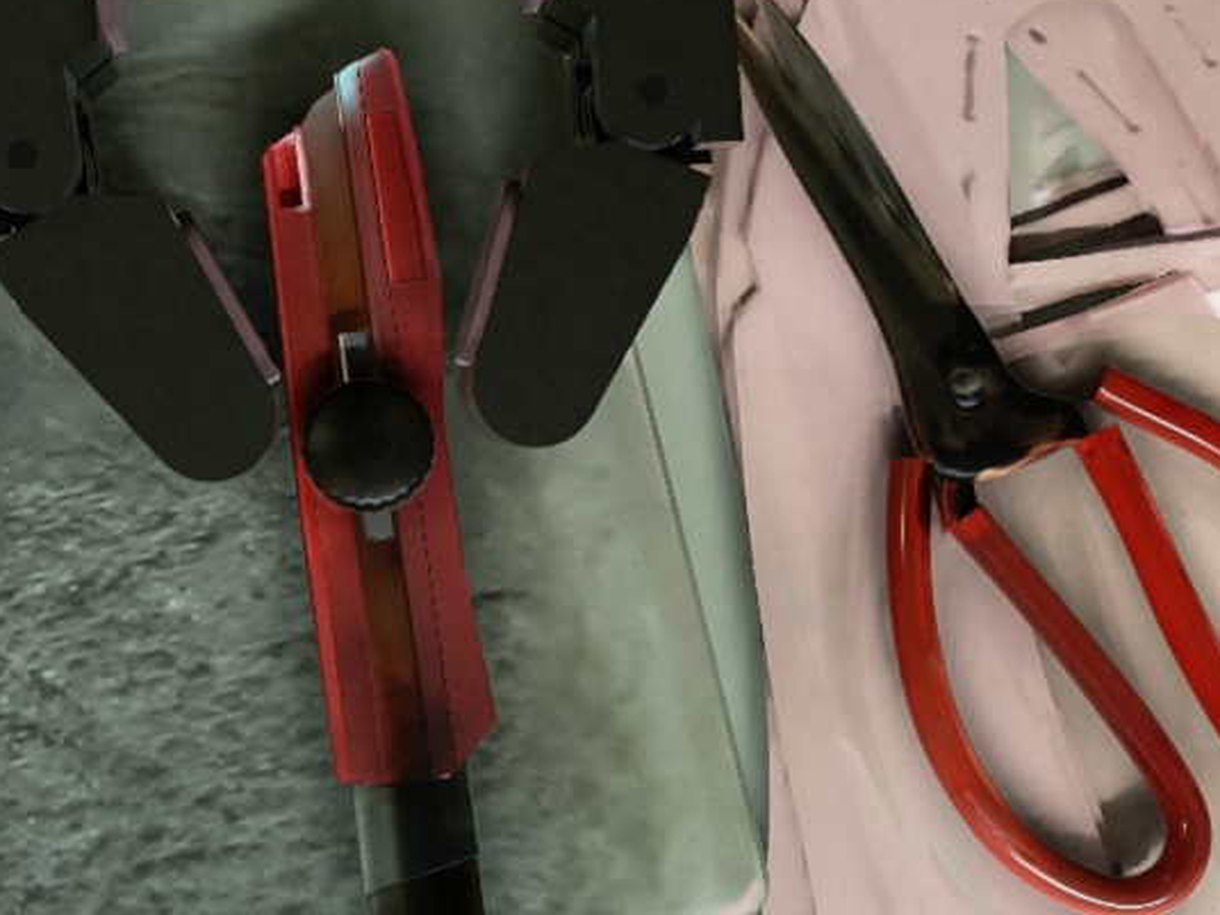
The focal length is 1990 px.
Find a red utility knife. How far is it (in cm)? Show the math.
Position in the image: (351, 303)
Opposite edges: (298, 498), (452, 478)
Apparent size = √((452 − 298)² + (498 − 478)²) = 155 px
Real size ≈ 2.6 cm
Distance = focal length × real size / apparent size = 1990 × 2.6 / 155 = 33.4 cm
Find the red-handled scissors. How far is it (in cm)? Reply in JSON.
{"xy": [902, 292], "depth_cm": 41.0}
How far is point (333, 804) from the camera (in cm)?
34.8
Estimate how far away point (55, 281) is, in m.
0.32
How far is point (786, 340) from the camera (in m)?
0.41
